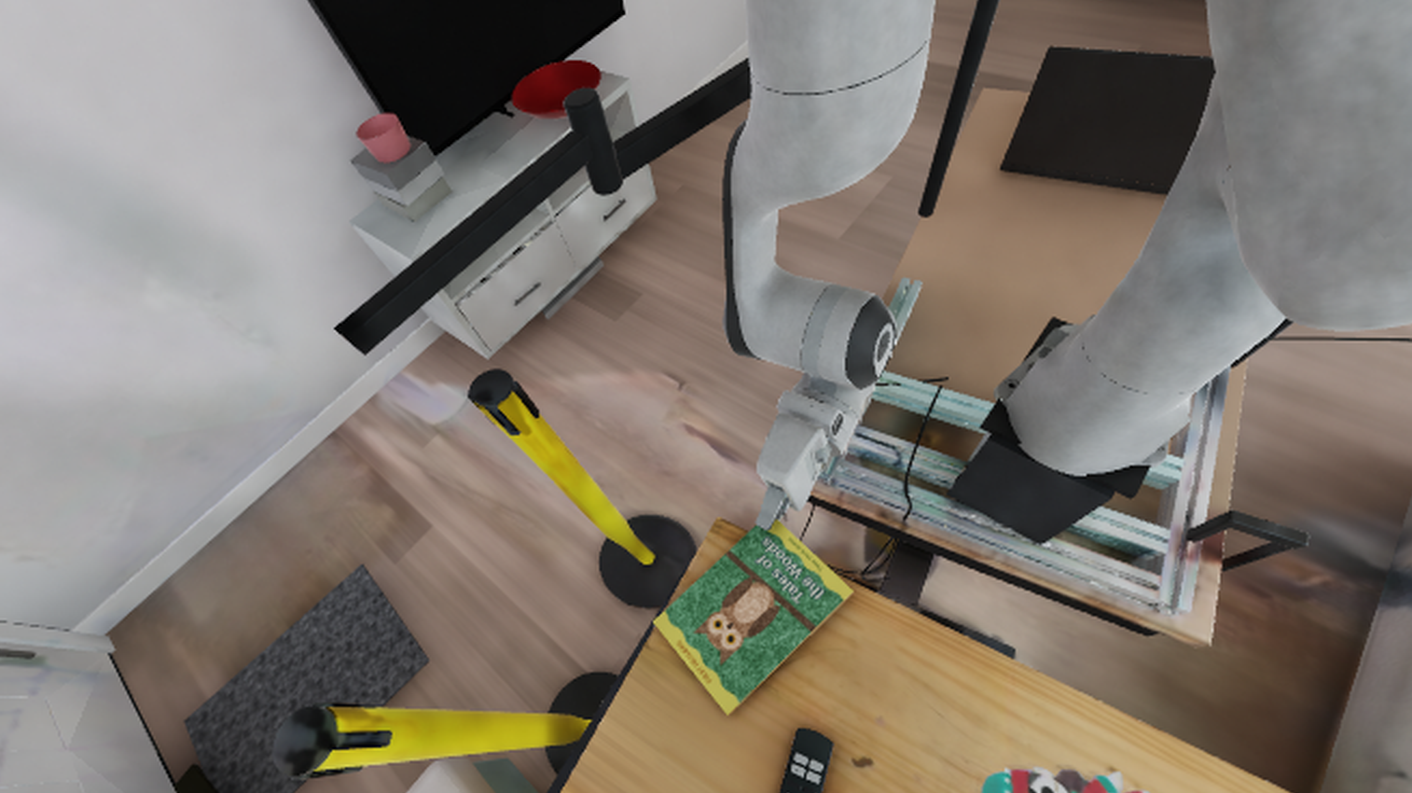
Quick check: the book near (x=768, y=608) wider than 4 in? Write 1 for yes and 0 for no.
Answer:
1
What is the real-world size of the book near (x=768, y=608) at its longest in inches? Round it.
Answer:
About 8 in.
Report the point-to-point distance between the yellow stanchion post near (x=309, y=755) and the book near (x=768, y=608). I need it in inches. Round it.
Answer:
I'd say 20 in.
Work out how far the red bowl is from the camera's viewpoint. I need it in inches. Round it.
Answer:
The red bowl sits about 69 in away.
